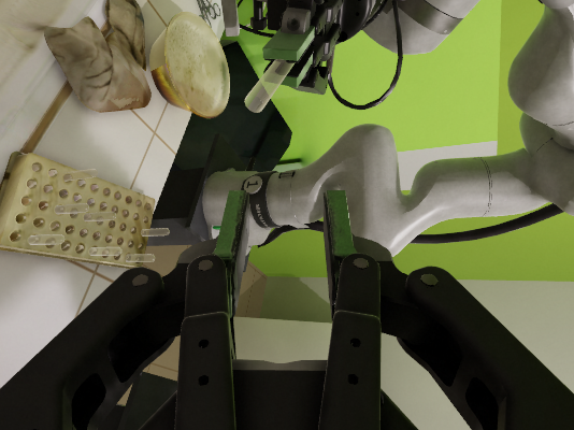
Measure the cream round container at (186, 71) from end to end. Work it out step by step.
Real span ≈ 18.2 cm
Edges: (168, 24), (214, 116)
Apparent span = √((214 − 168)² + (116 − 24)²) = 103 px
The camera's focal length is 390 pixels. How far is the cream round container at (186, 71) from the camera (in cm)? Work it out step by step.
Distance from the camera = focal length × real span ÷ apparent span = 390 × 18.2 ÷ 103 = 68.9 cm
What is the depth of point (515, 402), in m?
0.081
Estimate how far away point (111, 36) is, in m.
0.604
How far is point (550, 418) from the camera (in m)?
0.078
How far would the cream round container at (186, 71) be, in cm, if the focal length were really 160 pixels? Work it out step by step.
Distance from the camera = focal length × real span ÷ apparent span = 160 × 18.2 ÷ 103 = 28.3 cm
